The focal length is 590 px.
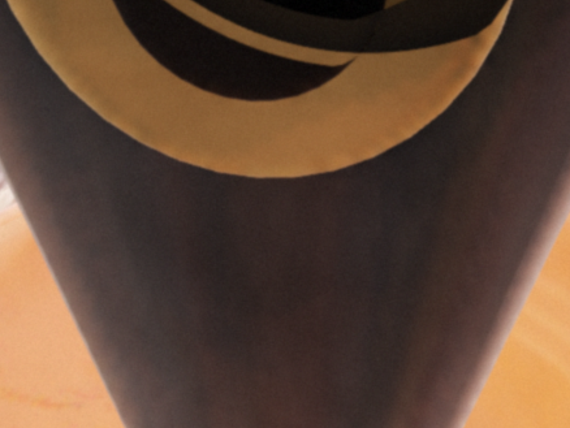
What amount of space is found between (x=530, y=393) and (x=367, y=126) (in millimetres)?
221

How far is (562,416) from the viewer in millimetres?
201

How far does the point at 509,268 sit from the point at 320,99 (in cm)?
1.4

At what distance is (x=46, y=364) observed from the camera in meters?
0.201

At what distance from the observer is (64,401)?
0.688ft

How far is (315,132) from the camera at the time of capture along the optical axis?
1.9cm

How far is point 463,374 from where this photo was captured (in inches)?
1.29

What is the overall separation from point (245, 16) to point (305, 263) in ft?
0.035

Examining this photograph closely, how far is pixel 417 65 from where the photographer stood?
1.7 cm

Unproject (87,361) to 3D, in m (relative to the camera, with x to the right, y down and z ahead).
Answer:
(-0.071, 0.053, 0.214)

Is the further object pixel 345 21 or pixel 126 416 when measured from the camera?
pixel 126 416

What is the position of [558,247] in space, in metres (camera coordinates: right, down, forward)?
(0.088, 0.011, 0.188)

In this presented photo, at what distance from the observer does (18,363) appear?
0.193 m

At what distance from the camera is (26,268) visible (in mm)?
189

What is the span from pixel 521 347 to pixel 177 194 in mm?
212

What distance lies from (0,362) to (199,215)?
191mm

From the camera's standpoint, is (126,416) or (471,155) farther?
(126,416)

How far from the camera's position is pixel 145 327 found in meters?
0.030

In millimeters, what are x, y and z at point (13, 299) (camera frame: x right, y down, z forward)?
(-85, 27, 188)

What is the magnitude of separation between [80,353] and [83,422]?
0.092ft
